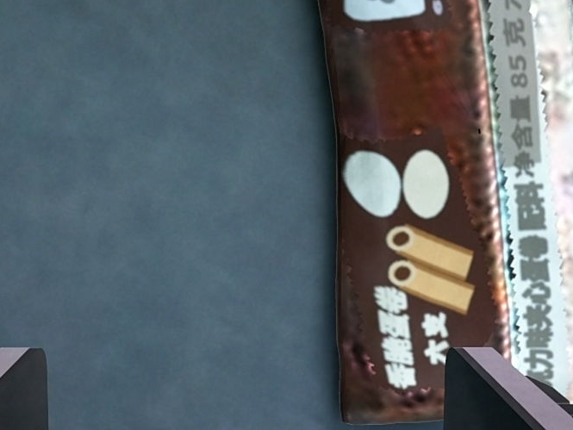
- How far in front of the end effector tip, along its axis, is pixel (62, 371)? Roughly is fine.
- roughly 13 cm
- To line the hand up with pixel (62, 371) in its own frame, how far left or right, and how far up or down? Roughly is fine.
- 7 cm left, then 4 cm down
